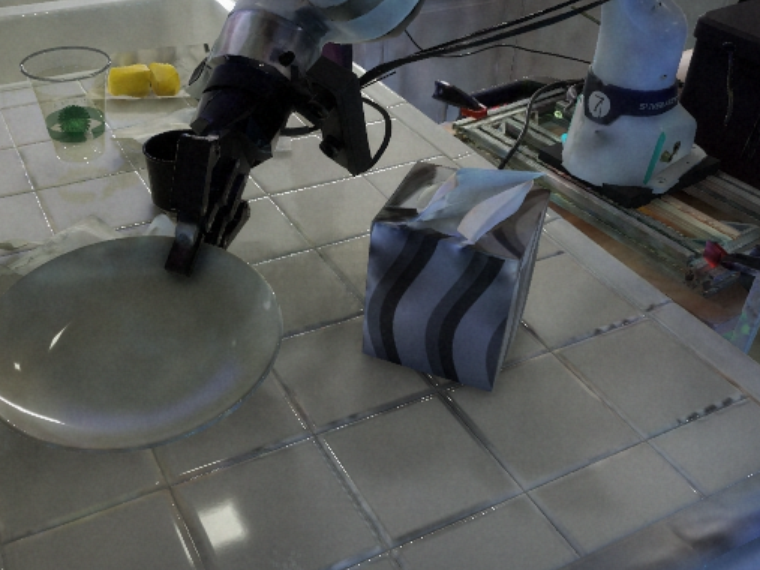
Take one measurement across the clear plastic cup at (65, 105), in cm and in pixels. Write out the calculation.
Actual span ≈ 12.9 cm
Edges: (65, 46), (65, 163)
Apparent span = 163 - 46 = 117 px
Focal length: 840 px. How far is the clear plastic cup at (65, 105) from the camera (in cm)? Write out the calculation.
Depth = focal length * actual span / apparent span = 840 * 12.9 / 117 = 92.6 cm
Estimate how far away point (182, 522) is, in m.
0.557
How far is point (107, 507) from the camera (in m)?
0.567
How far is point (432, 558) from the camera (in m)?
0.539
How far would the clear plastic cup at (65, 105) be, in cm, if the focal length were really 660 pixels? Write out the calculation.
Depth = focal length * actual span / apparent span = 660 * 12.9 / 117 = 72.8 cm
